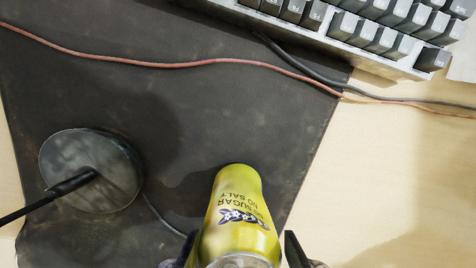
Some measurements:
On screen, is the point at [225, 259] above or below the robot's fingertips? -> Below.
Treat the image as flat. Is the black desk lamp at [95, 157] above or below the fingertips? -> Above.
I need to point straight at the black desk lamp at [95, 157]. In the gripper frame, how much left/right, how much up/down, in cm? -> 17.8 centimeters to the left; 6.1 centimeters up.
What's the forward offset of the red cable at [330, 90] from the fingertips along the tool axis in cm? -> 3.6 centimeters.
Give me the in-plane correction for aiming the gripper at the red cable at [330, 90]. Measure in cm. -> 10.2 centimeters to the right; 13.9 centimeters up.
